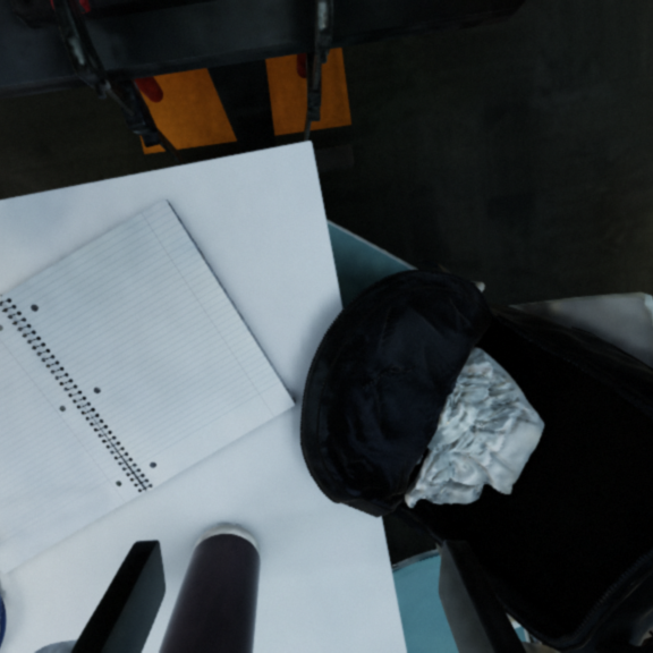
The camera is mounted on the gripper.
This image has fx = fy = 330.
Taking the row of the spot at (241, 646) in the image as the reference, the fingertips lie above it.
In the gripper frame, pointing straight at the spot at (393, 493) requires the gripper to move down.
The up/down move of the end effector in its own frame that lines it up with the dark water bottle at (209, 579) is 23.8 cm down.
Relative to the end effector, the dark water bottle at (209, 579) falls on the left.
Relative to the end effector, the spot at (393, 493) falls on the right.
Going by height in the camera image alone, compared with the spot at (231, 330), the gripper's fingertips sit lower.
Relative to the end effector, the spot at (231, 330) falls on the left.
